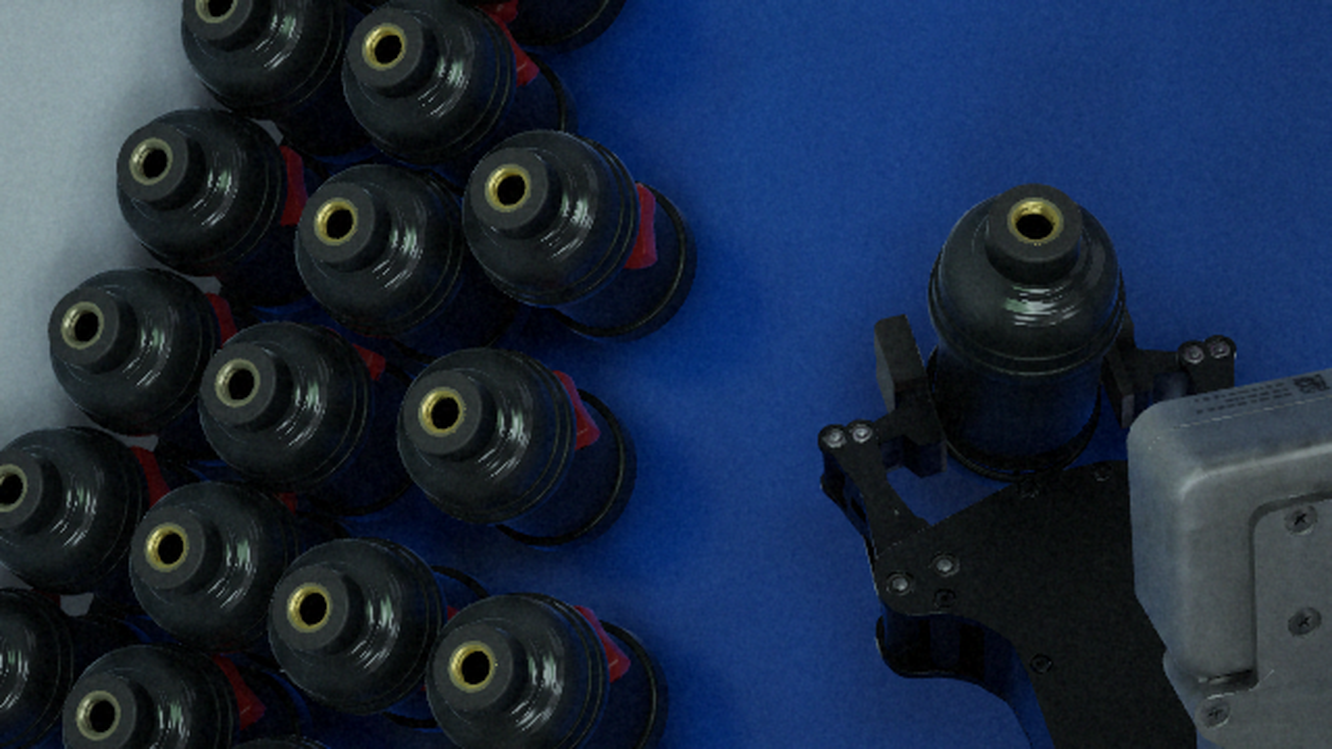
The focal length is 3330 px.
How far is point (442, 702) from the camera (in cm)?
74.5
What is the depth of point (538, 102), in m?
0.81
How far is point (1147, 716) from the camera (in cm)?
66.3
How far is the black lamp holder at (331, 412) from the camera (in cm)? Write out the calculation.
Real size: about 3.9 cm
Edges: (290, 495), (346, 339)
Apparent size = sqrt((346 - 290)^2 + (495 - 339)^2) = 166 px
Depth = focal length * real size / apparent size = 3330 * 3.9 / 166 = 78.2 cm
